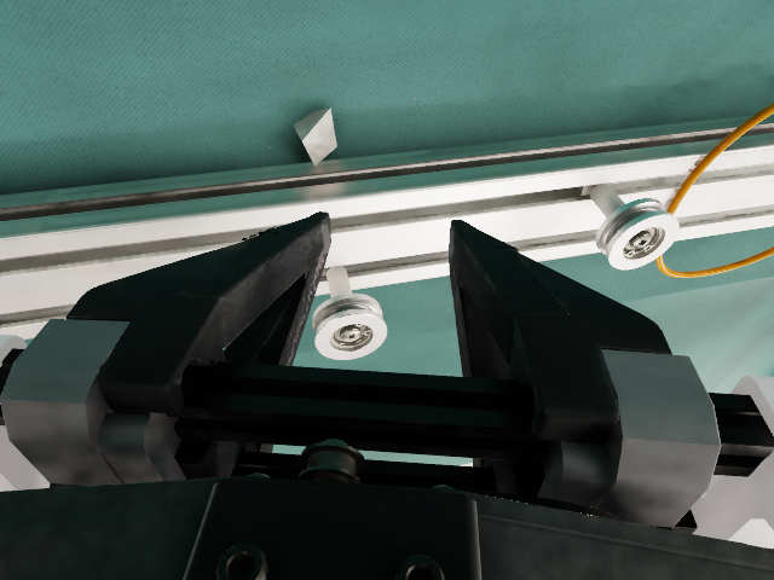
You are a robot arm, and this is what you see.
How far left or right of the fingertips is the white trapezoid located at (x=317, y=141)? I need it in millimetres. Answer: For the white trapezoid located at (x=317, y=141): 35 millimetres to the left.
How far does the hand need to go straight ahead to be even with the white trapezoid located at (x=317, y=141)? I need it in millimetres. Answer: Approx. 70 millimetres.
how much to nudge the hand left or right for point (x=529, y=213)
I need it in millimetres. Answer: Roughly 64 millimetres to the right.
Let me know if point (x=677, y=255) or point (x=80, y=186) is nearer to the fingertips. Answer: Should be point (x=80, y=186).
